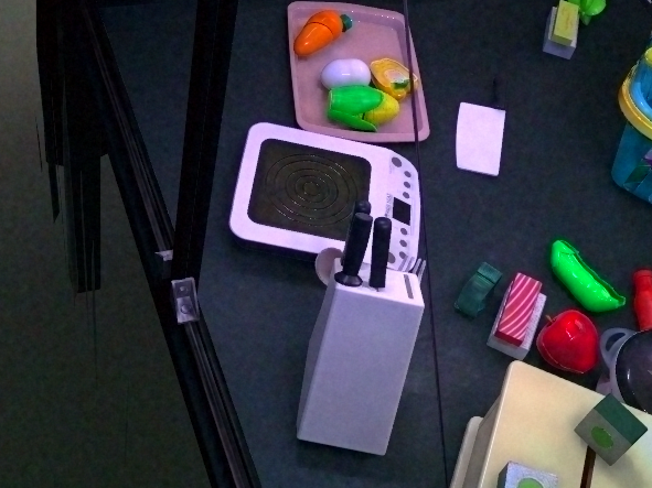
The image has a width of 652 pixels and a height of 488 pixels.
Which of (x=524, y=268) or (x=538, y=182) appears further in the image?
(x=538, y=182)

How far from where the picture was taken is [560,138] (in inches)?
41.93

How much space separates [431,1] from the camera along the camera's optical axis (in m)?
1.178

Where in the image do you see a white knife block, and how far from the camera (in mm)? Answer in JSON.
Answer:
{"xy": [354, 326], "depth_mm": 714}

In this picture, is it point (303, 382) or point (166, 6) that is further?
point (166, 6)

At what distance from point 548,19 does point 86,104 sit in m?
0.655

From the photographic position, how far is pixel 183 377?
78.8 cm

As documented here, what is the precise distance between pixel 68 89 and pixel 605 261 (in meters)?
0.774

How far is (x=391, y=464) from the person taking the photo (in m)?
0.773

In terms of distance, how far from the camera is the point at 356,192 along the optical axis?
0.907m

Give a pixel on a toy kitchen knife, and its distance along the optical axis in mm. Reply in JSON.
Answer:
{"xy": [377, 244], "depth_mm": 704}

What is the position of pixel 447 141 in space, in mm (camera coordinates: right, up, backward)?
(135, 114, -1026)

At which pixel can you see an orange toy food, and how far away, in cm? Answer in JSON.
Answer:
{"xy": [323, 18], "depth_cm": 105.3}

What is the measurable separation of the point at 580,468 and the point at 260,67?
1.893 feet

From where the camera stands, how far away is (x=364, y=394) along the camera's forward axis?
0.733 meters

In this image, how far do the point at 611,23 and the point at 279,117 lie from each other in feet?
1.664

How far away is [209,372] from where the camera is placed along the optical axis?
30.64 inches

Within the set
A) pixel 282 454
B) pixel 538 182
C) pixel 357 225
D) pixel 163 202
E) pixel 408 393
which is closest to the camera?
pixel 357 225

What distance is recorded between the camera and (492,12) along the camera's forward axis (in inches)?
46.79

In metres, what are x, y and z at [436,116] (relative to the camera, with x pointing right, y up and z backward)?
(0.125, 0.145, -1.048)

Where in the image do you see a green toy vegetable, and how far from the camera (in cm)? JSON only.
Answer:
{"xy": [578, 288], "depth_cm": 90.5}
